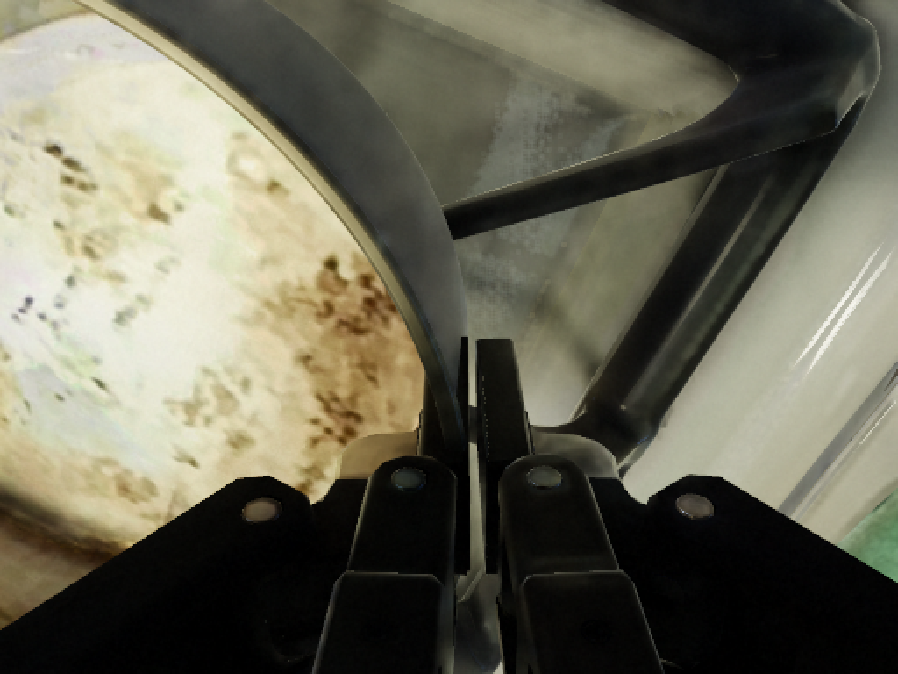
Operator: What distance separates the burner grate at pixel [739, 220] from the camera?
Robot: Approximately 21.1 centimetres.
Operator: Align with the burner grate: left or right?
Robot: right
